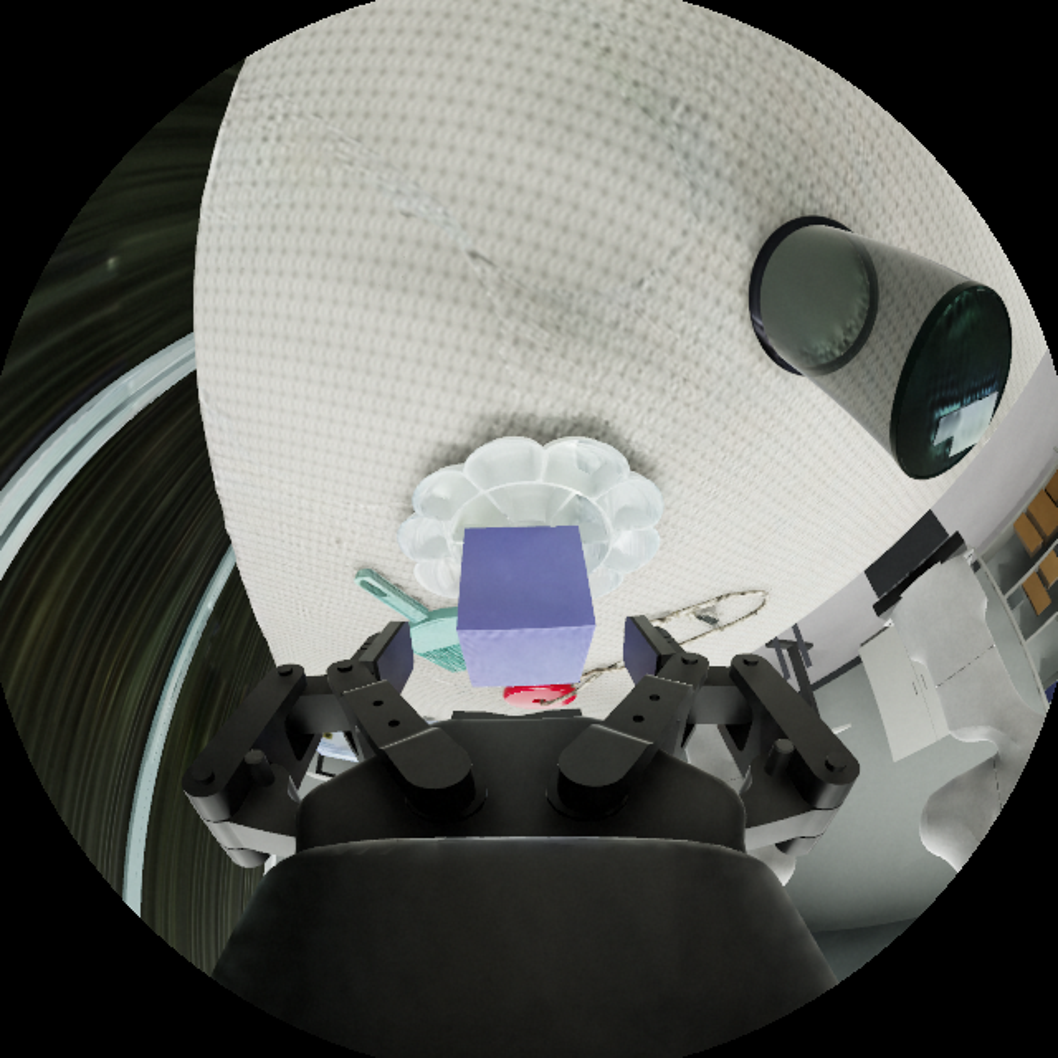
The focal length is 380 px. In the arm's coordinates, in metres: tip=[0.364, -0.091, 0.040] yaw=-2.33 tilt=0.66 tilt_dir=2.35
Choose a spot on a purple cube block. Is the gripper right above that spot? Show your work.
Purple cube block: at (503, 581)
Where the gripper would land: (519, 480)
Offset right in the picture: about -0.008 m
Offset up in the picture: about -0.023 m
Picture right, in the arm's axes = (cos(yaw), sin(yaw)) = (cos(-2.33), sin(-2.33)) = (-0.688, -0.725)
Picture up, in the arm's axes = (-sin(yaw), cos(yaw)) = (0.725, -0.688)
Move = offset right * picture right + offset up * picture up = -0.008 * (-0.688, -0.725) + (-0.023) * (0.725, -0.688) = (-0.011, 0.022) m
Goal = tip + move = (0.364, -0.091) + (-0.011, 0.022) = (0.353, -0.069) m
Length of the move = sqrt((-0.011)^2 + 0.022^2) = 0.025 m
Lined up (within 0.02 m)? 0.025 >= 0.02, so no
